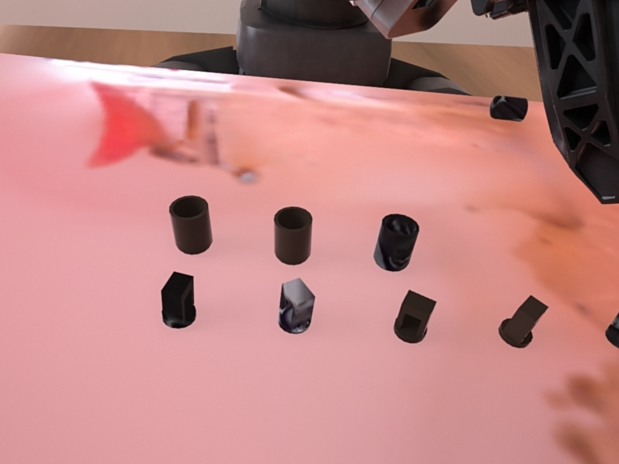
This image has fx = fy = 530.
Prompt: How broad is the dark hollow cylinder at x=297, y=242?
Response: 1.4 centimetres.

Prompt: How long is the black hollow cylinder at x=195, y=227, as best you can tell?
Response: 2.3 centimetres.

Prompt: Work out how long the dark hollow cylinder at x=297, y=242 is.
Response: 2.3 centimetres.

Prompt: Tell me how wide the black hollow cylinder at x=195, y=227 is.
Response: 1.4 centimetres.

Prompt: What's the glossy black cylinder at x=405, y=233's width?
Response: 1.4 centimetres.

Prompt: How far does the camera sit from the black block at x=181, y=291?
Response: 16.9 centimetres.

